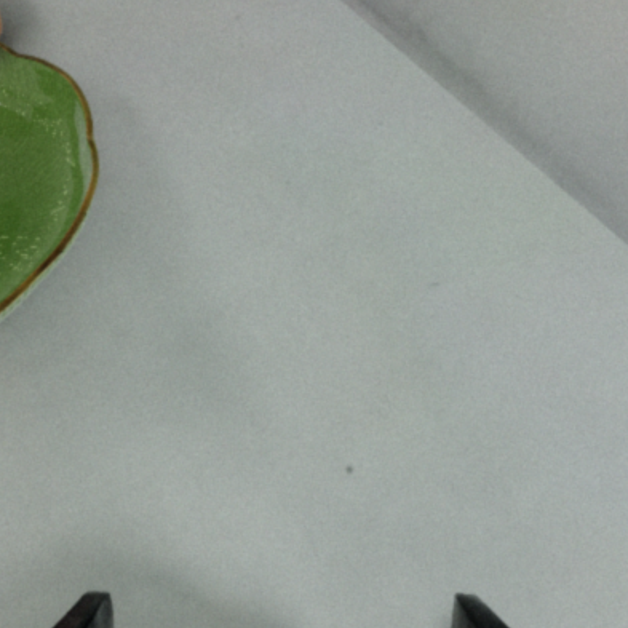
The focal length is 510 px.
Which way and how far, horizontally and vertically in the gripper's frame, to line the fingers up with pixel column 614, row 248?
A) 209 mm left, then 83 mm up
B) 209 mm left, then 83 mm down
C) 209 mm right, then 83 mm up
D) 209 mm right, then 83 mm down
C)
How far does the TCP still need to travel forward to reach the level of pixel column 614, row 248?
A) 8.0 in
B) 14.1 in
A)
